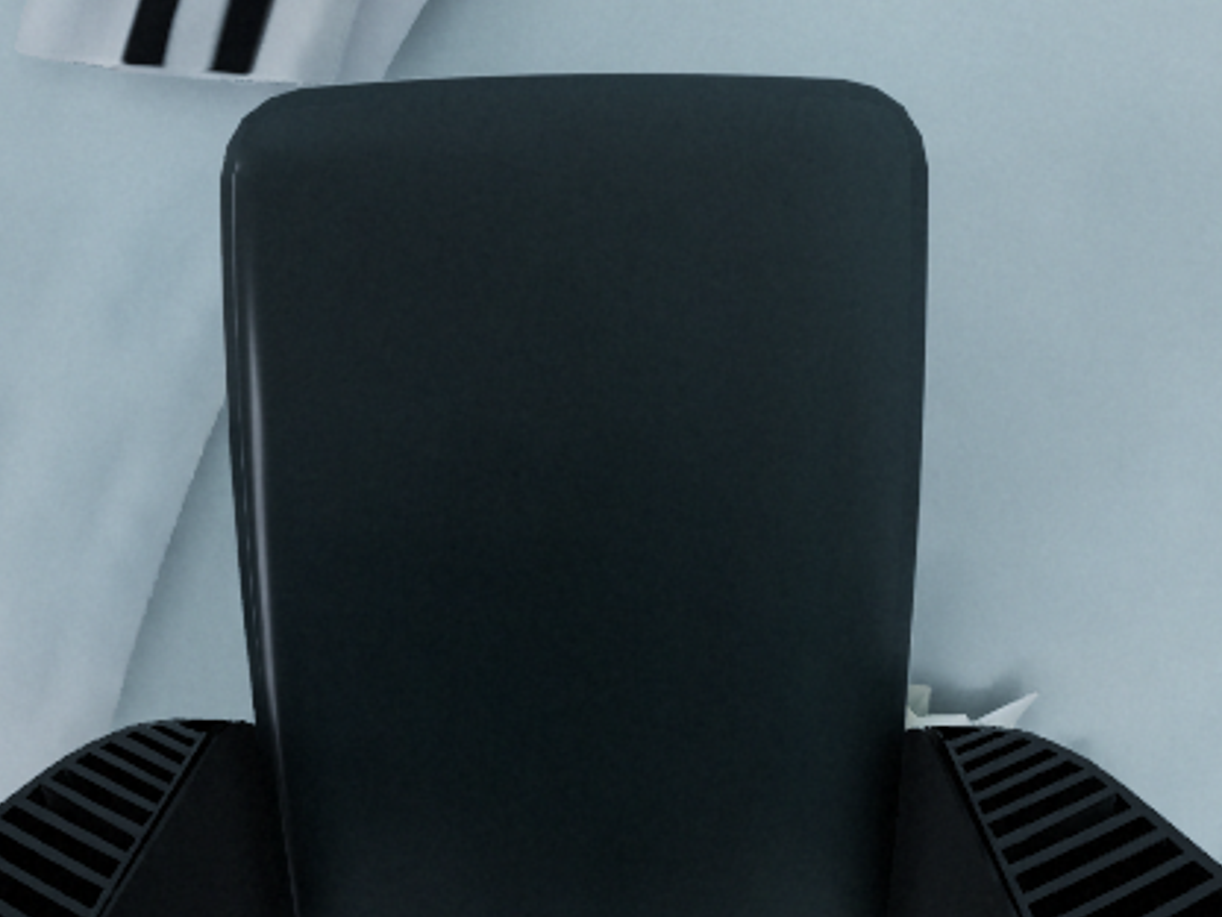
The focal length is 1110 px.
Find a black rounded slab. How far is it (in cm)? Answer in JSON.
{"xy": [671, 515], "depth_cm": 9.6}
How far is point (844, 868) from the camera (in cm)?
10.6
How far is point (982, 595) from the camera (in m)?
0.27
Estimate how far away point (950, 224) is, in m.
0.22
